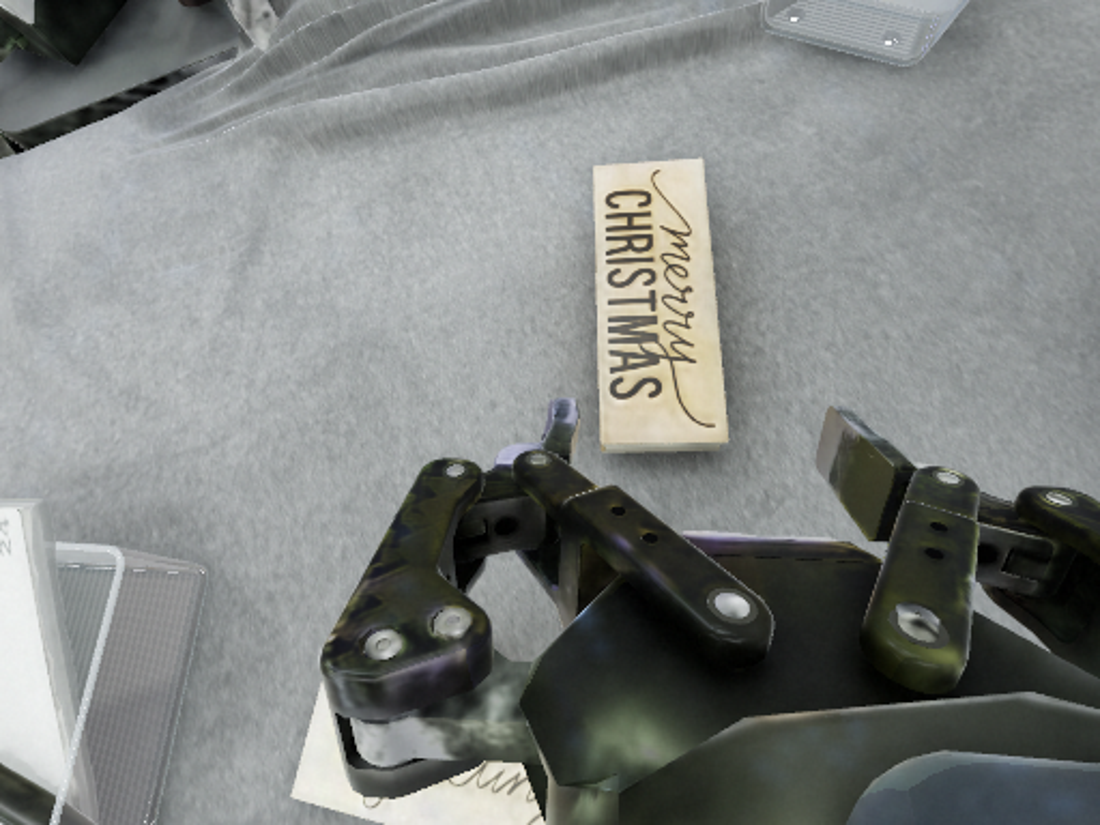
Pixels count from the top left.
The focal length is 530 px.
Ignore everything else; how wide is the wooden block at <667, 269>, in cm?
5.0cm

Could you estimate how far the wooden block at <667, 269> is from the camera, in cm?
23.1cm

